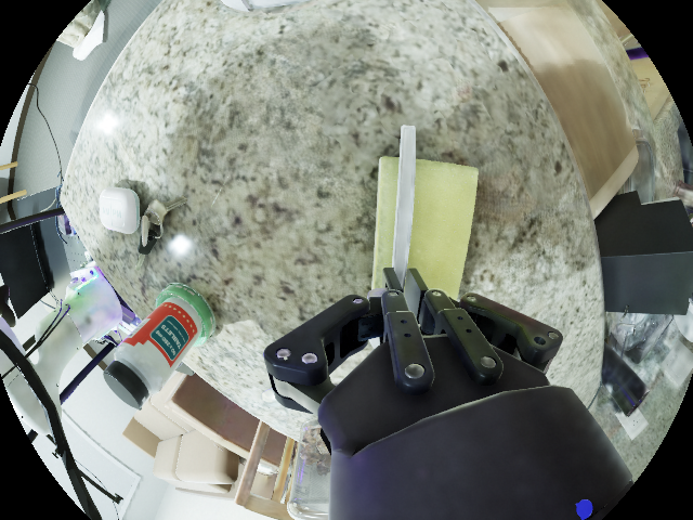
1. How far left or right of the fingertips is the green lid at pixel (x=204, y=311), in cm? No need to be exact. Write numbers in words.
left: seventeen centimetres
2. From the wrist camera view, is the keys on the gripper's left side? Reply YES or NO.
YES
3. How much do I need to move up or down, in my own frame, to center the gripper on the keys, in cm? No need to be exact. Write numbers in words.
up: two centimetres
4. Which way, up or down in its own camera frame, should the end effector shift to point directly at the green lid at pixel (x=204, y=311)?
down
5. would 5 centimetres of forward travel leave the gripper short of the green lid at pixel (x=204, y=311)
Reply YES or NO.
NO
